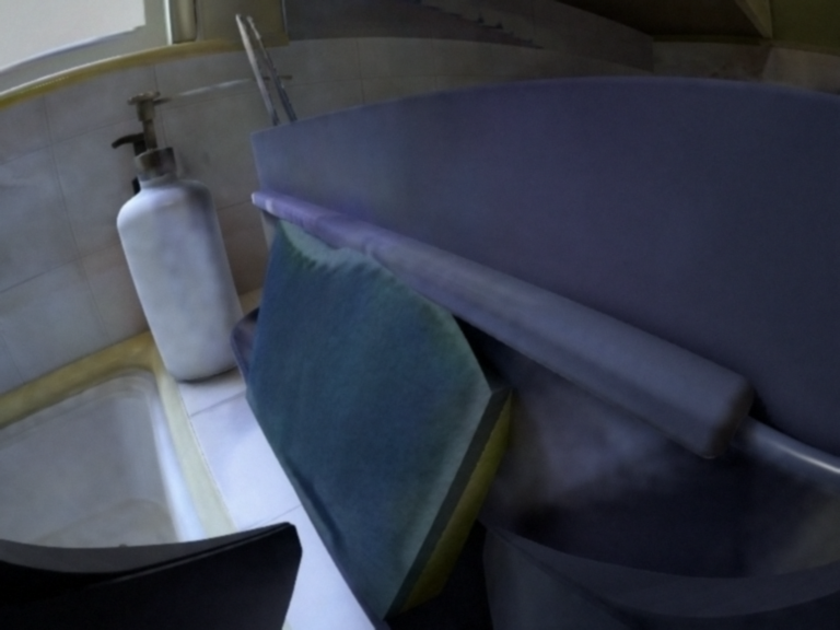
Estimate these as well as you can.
Centering the tool tip on the utensil at x=244, y=33 calls for a sideways translation of 11.1 centimetres to the left.
In the left-right direction, the spot at x=63, y=329 is displaced from the claw by 33.2 centimetres to the left.
The end effector points straight at the white soap dispenser at x=182, y=253 after shifting 14.5 centimetres to the left and 2.9 centimetres up.
The jaws are nearer to one of the spot at x=280, y=68 and the spot at x=321, y=238, namely the spot at x=321, y=238.
The fingertips would draw even with the utensil at x=244, y=33 after a forward move of 21.9 centimetres.
